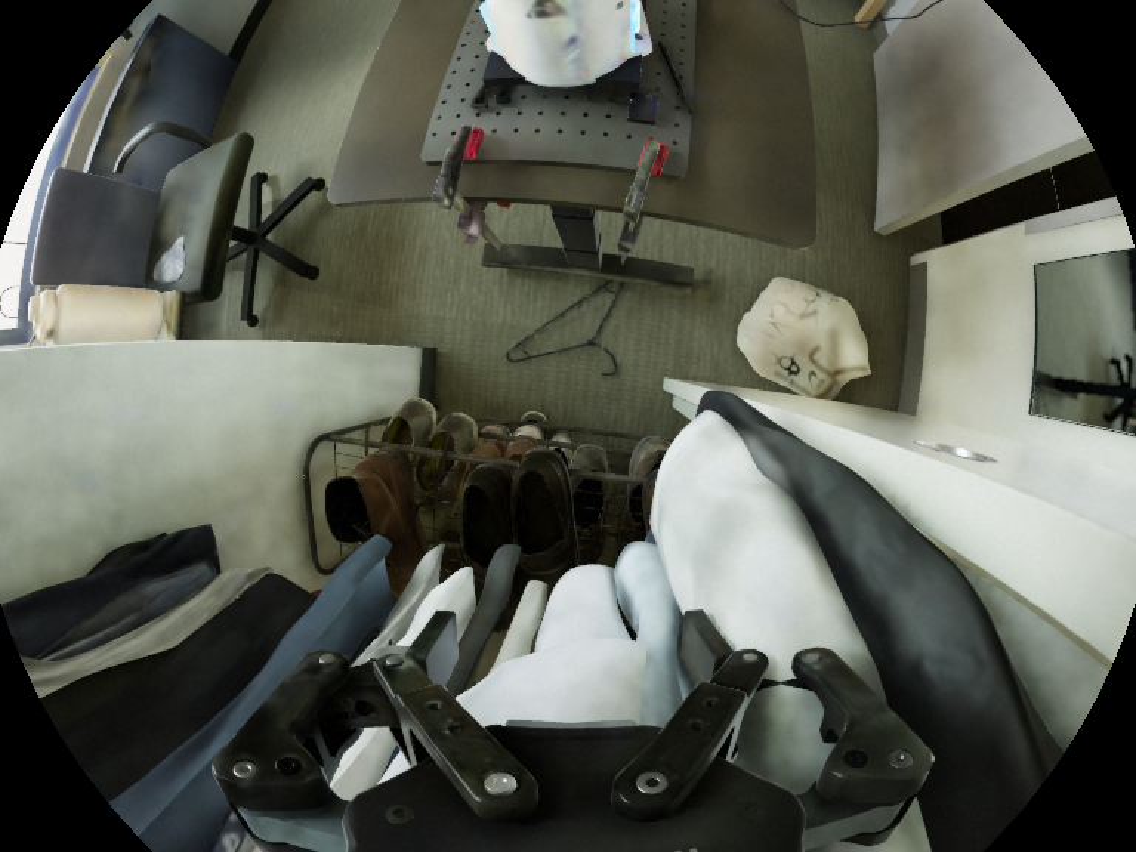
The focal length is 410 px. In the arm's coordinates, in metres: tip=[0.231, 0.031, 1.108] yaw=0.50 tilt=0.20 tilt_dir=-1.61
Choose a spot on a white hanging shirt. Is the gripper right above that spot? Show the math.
White hanging shirt: pixel (703, 479)
Going straight down, the gripper lands at: (604, 400)
Error right in the image ≈ 0.065 m
Error up in the image ≈ 0.041 m (as if seen from straight overhead; perspective puts the point's pixel below the landing spot)
Image right, in the arm's axes = (cos(yaw), sin(yaw)) = (cos(0.50), sin(0.50)) = (0.878, 0.479)
Image up, in the arm's axes = (-sin(yaw), cos(yaw)) = (-0.479, 0.878)
Move = error right × image right + error up × image up = 0.065 × (0.878, 0.479) + 0.041 × (-0.479, 0.878) = (0.037, 0.067) m
New position = tip + move = (0.231, 0.031) + (0.037, 0.067) = (0.268, 0.098) m
Distance to move = √(0.037² + 0.067²) = 0.077 m
Lined up (within 0.02 m)? 0.077 ≥ 0.02, so no
